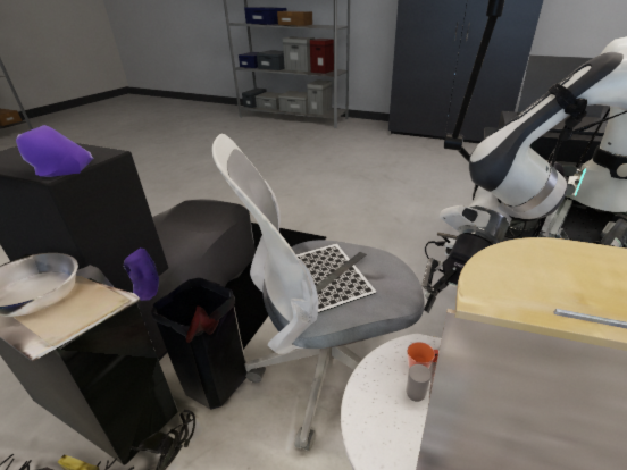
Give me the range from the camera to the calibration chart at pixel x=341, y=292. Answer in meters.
1.15
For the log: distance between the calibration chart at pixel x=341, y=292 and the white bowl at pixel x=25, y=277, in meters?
0.89
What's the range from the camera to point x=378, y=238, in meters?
2.26
